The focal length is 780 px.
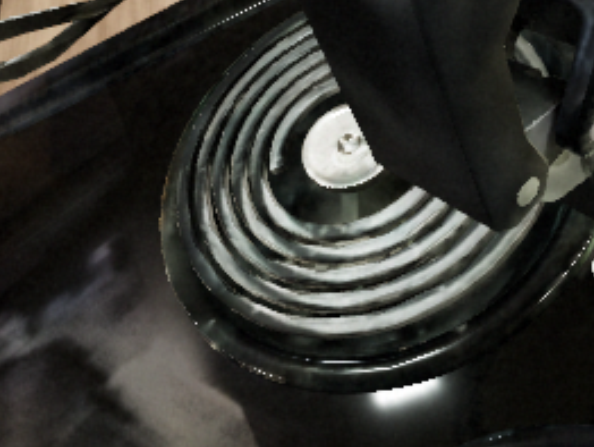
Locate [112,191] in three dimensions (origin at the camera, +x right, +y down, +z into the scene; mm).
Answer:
(-113, -20, 466)

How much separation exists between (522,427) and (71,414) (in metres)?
0.221

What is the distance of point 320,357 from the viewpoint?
0.354m

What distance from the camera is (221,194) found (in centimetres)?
40.9

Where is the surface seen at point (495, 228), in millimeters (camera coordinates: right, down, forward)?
(31, 0, 128)

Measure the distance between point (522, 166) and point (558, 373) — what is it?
0.684ft

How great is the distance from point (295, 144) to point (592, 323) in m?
0.197

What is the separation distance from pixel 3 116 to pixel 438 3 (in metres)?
0.506

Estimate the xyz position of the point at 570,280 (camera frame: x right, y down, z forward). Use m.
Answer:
(0.105, 0.020, 0.325)

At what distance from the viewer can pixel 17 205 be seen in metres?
0.501

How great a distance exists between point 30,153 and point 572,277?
1.171ft

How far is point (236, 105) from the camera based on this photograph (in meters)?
0.439

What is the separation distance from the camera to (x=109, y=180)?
472 mm

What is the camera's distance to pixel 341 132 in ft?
1.292

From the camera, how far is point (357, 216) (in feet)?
1.376

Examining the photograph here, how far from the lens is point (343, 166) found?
1.257 ft

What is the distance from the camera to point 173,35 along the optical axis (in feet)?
1.643
